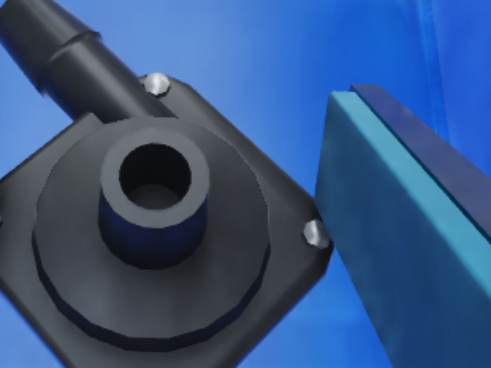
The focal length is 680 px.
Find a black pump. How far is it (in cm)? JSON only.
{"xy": [173, 286], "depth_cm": 8.3}
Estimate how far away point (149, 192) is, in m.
0.087
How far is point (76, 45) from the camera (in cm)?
10.1
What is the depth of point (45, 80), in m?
0.102
